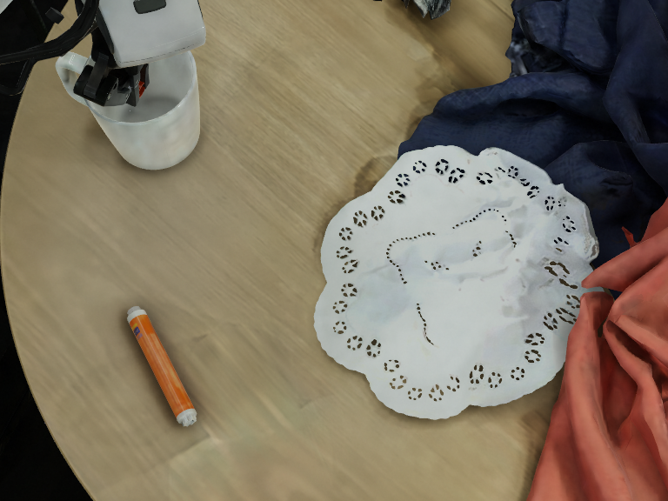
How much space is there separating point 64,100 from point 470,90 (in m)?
0.358

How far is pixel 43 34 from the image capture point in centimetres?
130.7

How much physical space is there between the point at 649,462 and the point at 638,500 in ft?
0.115

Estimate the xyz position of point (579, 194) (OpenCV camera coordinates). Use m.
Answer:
(0.194, -0.044, 1.038)

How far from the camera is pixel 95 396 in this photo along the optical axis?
1023 mm

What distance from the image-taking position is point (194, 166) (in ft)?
3.663

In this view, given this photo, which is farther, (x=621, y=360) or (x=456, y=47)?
(x=456, y=47)

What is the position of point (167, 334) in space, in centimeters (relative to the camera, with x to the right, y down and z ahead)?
(-13.3, 6.7, 104.4)

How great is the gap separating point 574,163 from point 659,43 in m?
0.125

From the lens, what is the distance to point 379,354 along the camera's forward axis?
101.9cm

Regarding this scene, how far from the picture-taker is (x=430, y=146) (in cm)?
109.2

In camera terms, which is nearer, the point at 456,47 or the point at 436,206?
the point at 436,206

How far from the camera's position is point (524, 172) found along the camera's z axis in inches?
41.70

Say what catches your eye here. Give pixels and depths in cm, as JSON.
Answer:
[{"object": "orange marker", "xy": [158, 364], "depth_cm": 101.5}, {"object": "white paper doily", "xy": [480, 295], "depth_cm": 102.2}]

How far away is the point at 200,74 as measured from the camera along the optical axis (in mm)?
1161

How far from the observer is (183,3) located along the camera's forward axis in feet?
2.883

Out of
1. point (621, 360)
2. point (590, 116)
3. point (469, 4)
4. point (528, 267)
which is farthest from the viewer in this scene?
point (469, 4)

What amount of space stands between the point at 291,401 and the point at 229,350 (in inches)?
2.65
